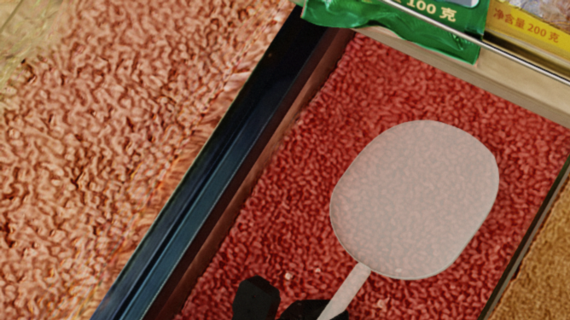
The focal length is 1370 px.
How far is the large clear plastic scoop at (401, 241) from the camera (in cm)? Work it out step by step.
True size ≈ 19.0 cm
Edge pixels: (332, 190), (442, 271)
Size in the image = √((442 - 332)² + (271 - 190)²) = 137 px
Depth = focal length × true size / size in the image = 1370 × 19.0 / 137 = 190.0 cm
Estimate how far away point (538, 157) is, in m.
1.906
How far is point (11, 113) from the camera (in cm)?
203.2
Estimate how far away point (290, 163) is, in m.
1.928
